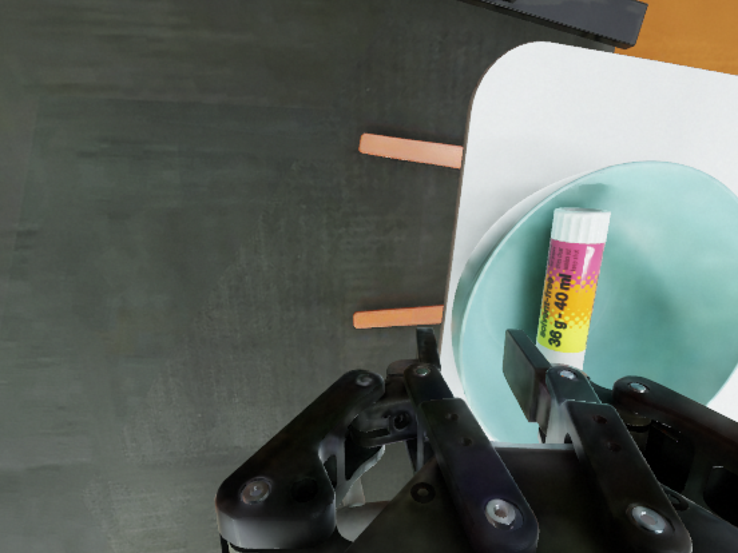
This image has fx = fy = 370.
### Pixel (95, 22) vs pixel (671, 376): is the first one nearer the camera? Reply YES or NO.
NO

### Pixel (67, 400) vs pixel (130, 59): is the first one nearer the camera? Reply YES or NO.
NO

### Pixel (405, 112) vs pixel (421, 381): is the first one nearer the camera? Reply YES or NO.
NO

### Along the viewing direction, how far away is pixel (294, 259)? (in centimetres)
86.4 cm

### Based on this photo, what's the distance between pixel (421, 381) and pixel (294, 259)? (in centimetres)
77.7 cm

